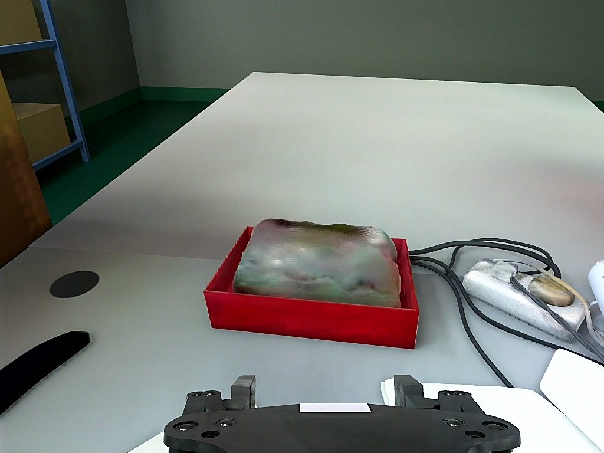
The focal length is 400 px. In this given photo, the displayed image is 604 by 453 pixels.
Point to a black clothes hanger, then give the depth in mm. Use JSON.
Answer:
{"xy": [48, 355], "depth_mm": 365}

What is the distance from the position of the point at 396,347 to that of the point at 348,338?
4.9cm

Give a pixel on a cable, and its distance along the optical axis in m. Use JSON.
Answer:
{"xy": [529, 263], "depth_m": 0.443}

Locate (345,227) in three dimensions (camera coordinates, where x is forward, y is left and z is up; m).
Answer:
(0.474, -0.053, -0.001)

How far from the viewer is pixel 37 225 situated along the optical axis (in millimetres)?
603

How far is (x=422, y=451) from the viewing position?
8.7 centimetres

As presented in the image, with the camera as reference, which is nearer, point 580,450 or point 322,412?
point 322,412

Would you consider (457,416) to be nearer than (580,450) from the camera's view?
Yes

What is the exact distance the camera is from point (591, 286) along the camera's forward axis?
1.482ft

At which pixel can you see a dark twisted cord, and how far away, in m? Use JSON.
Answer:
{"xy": [559, 319], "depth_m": 0.393}

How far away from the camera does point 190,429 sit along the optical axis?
0.332ft

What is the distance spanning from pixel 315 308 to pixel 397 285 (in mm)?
87

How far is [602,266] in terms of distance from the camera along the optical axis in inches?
17.64

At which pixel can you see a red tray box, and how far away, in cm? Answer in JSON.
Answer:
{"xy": [357, 330], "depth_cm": 39.5}

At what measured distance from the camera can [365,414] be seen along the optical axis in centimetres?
11.1

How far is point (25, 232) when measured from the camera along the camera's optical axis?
579 mm

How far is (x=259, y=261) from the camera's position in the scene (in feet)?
1.32

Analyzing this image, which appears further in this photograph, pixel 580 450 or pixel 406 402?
pixel 580 450

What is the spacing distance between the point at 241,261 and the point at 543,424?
0.30 m

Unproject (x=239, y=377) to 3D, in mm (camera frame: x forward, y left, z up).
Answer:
(166, 26, -63)

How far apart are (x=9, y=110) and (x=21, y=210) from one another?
13.8 centimetres
